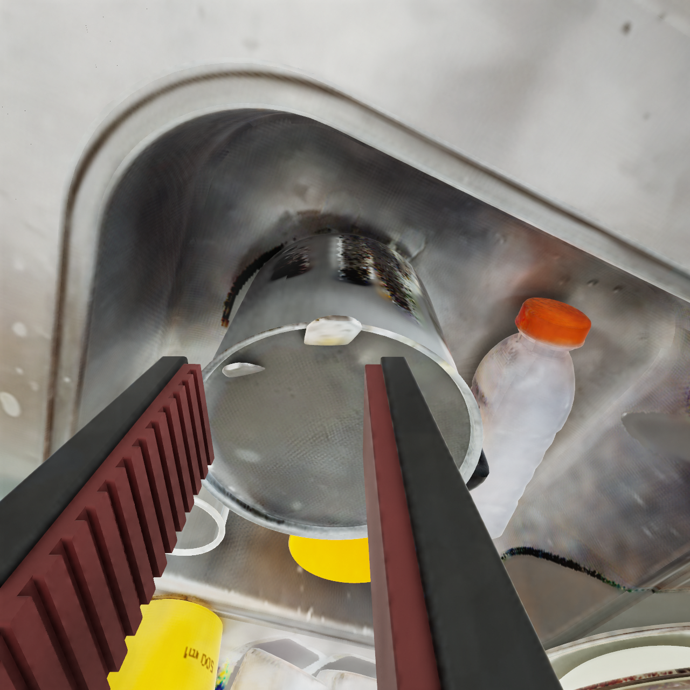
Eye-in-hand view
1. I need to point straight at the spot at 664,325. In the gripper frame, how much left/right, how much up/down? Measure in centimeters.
Right: 24.5 centimeters / down: 6.3 centimeters
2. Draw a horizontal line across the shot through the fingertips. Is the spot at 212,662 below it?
Yes
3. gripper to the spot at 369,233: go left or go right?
Right
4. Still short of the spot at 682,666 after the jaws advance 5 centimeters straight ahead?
Yes
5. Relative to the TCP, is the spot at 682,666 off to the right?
Yes
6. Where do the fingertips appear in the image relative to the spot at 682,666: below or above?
Above
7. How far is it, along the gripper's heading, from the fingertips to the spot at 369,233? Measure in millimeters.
222 millimeters
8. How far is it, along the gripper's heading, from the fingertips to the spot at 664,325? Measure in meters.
0.219 meters
